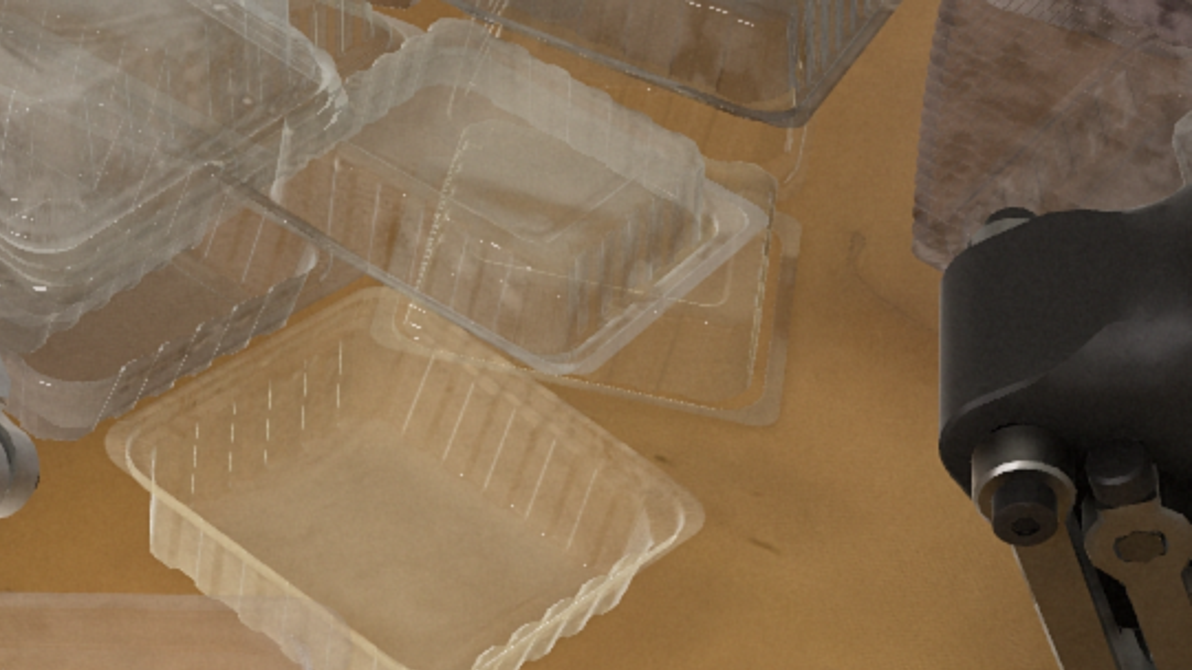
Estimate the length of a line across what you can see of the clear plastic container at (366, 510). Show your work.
Actual size ≈ 10.0 cm
Edge pixels: (216, 368), (570, 634)
Size in the image = sqrt((570 - 216)^2 + (634 - 368)^2) = 443 px
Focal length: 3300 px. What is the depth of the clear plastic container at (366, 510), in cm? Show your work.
Depth = focal length * actual size / size in the image = 3300 * 10.0 / 443 = 74.5 cm
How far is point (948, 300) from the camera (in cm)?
34.1
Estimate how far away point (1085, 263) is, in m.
0.329
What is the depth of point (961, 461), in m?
0.332
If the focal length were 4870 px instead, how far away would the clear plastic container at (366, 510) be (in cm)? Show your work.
Depth = focal length * actual size / size in the image = 4870 * 10.0 / 443 = 109.9 cm
